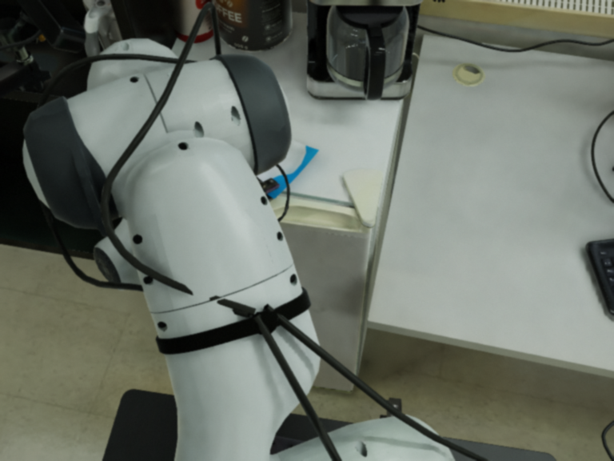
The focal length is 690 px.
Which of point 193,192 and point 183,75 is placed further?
point 183,75

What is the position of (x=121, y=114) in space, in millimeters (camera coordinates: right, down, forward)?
(-140, -88, 519)

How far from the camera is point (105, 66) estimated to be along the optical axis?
0.61 m

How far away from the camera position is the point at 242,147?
1.806 ft

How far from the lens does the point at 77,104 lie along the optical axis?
52.8 centimetres

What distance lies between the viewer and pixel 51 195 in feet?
1.70

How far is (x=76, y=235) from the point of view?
2.12 metres

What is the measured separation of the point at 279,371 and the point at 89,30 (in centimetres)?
103.9

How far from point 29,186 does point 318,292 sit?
1.25 m

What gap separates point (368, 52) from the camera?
3.750 ft

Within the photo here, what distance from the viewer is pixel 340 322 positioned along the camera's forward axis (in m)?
1.51

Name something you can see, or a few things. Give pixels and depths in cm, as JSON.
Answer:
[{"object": "glass coffee carafe", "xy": [364, 42], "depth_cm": 117.3}]

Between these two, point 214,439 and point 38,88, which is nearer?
point 214,439

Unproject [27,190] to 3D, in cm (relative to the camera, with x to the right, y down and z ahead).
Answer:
(-90.1, -13.0, 221.6)

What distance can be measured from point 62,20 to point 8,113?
1449mm

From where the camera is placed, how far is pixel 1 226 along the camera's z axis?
2.14 metres

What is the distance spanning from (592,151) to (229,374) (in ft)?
3.75

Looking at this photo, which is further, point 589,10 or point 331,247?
point 589,10
